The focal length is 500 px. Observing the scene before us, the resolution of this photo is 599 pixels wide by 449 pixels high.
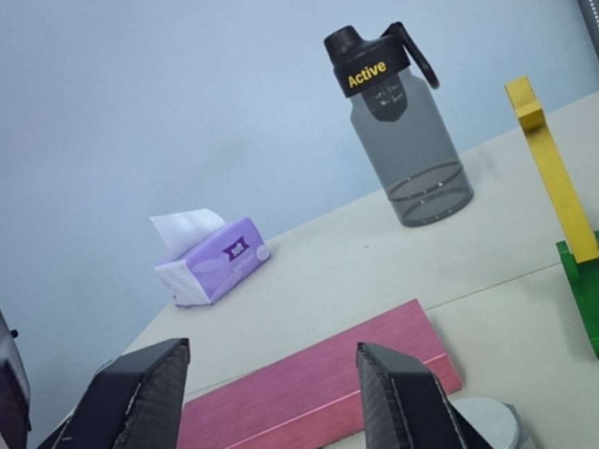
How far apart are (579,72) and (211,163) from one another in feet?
2.186

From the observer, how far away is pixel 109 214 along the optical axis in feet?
4.083

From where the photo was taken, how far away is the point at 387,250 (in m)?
0.479

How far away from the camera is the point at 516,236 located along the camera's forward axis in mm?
375

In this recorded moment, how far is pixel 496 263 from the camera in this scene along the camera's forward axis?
1.152 ft

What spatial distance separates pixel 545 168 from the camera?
0.887 ft

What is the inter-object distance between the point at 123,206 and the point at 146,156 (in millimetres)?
179

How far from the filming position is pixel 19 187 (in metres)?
1.367

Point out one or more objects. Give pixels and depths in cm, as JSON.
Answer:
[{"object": "clear grey water bottle", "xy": [413, 170], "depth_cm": 46.7}, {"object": "purple tissue pack", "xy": [205, 253], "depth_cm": 59.0}]

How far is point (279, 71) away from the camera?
0.871 metres

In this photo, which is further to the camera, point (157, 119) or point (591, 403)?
point (157, 119)

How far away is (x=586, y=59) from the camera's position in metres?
0.669

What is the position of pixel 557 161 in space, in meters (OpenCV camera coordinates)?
(0.137, -0.034, 0.268)

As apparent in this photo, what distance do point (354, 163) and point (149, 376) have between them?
828 mm

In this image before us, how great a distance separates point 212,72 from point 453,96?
44.4cm

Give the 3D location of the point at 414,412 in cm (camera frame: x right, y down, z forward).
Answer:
(1.5, 2.5, 6.7)

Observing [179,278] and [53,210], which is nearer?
[179,278]
